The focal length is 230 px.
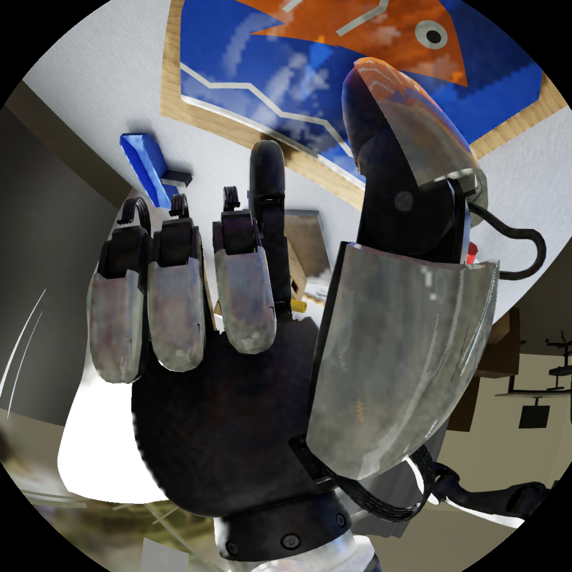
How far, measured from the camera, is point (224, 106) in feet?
0.267

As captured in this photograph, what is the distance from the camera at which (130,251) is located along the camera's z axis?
0.060m

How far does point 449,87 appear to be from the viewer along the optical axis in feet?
0.144

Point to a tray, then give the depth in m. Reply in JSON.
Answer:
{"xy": [156, 185], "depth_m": 0.285}

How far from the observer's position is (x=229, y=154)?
21.3 centimetres

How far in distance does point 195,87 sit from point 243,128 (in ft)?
0.111

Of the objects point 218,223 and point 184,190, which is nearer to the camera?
point 218,223

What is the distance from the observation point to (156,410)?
2.55 inches

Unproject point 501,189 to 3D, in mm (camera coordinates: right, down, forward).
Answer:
(194, -87, 130)

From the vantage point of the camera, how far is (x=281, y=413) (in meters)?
0.071

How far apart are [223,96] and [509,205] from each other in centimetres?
25.1

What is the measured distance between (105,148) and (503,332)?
1.960 meters

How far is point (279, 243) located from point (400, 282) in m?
0.089

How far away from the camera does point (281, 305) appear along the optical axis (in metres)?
0.126

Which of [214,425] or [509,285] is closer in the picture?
[214,425]

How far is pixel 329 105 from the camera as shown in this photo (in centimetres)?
7.1

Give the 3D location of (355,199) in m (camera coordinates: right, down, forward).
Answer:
(0.040, -0.050, 0.124)

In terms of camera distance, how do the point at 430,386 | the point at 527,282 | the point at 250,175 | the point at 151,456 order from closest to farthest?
the point at 430,386
the point at 151,456
the point at 250,175
the point at 527,282
